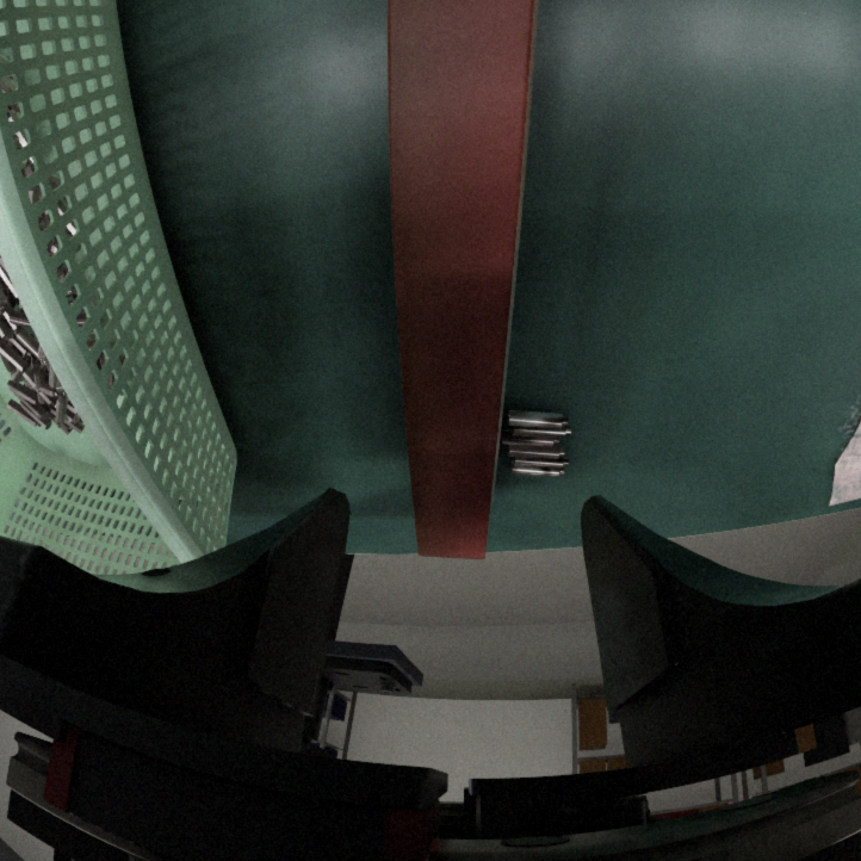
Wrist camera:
Along where the gripper points, the separation between its tips and the spot at <813, 75> is 43 mm.
The lateral offset of the green plastic basket @ <136, 291> from the gripper fingertips is 90 mm to the left.
Along the gripper's pointing direction, the green plastic basket @ <136, 291> lies ahead of the fingertips by 19 mm.
